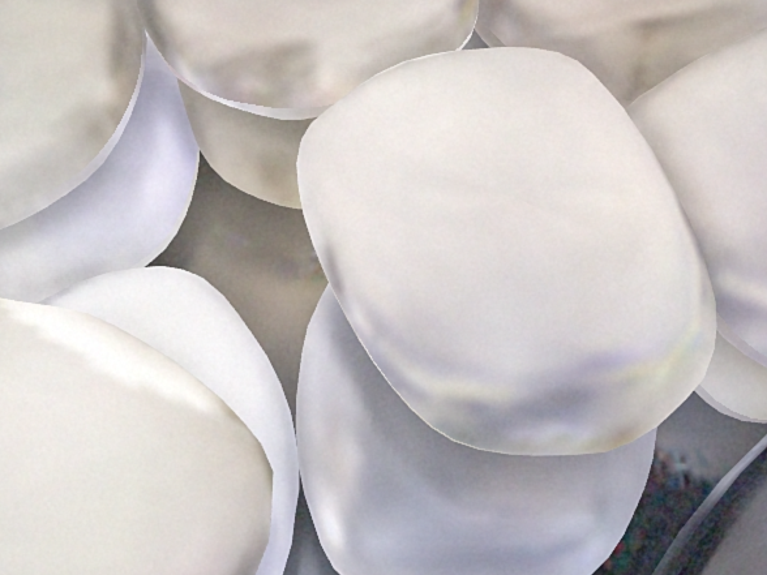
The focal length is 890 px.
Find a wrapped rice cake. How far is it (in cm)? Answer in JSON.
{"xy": [575, 270], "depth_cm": 17.9}
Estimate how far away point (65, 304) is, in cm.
22.1
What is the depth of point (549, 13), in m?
0.225
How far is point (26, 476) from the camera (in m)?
0.163
